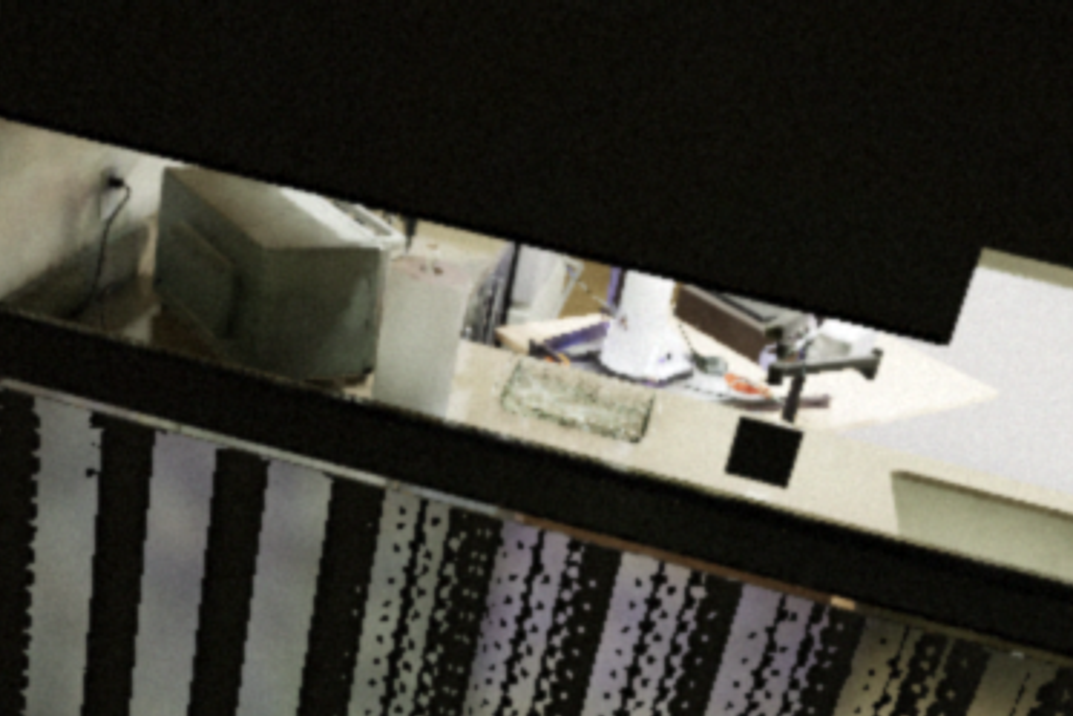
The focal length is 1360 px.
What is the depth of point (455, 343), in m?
2.28
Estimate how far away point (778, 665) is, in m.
2.28
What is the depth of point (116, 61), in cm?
206.0
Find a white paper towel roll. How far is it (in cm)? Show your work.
Location: (409, 366)
Edges: (383, 327), (460, 341)
Apparent span = √((460 - 383)² + (341 - 327)²) = 78 px
Physical span ≈ 13.0 cm
Depth = focal length · physical span / apparent span = 1360 · 13.0 / 78 = 226.7 cm
